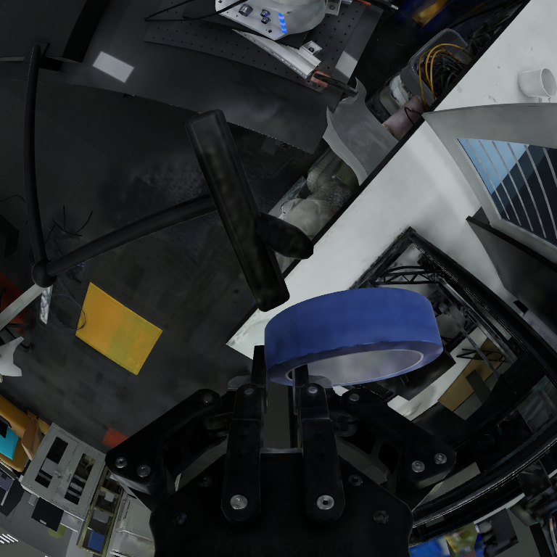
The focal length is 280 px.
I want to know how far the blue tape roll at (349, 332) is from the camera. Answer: About 11.0 cm.
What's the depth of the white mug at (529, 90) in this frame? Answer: About 34.0 cm.
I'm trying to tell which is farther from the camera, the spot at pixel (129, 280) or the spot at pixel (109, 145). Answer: The spot at pixel (129, 280).
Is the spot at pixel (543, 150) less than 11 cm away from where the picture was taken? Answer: No.
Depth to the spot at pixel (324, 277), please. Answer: About 59.0 cm.
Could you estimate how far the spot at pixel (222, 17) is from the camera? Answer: About 37.6 cm.
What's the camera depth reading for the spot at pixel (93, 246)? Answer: About 33.6 cm.
